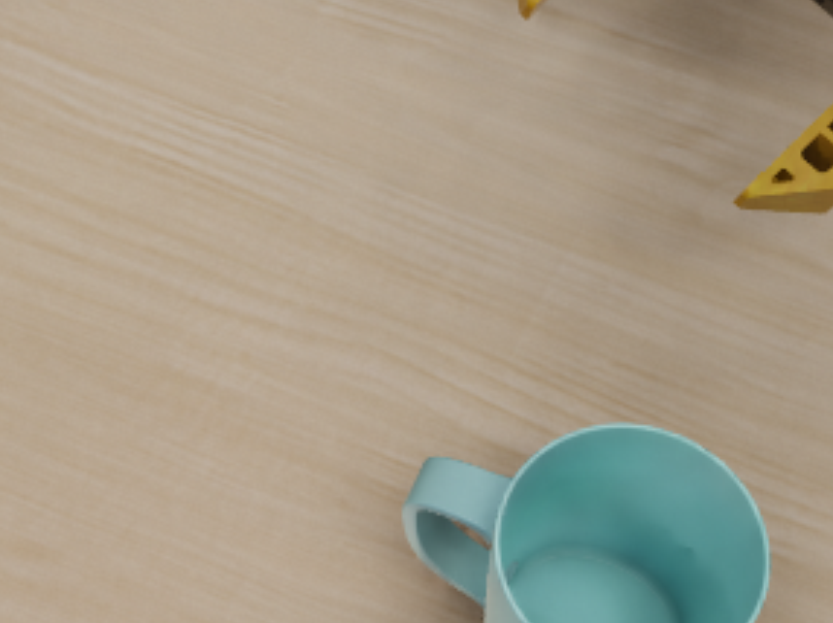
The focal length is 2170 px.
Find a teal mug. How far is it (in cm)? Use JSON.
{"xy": [592, 580], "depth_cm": 80.0}
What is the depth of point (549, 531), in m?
0.789
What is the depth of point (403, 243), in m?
0.863
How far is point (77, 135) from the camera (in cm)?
89.0
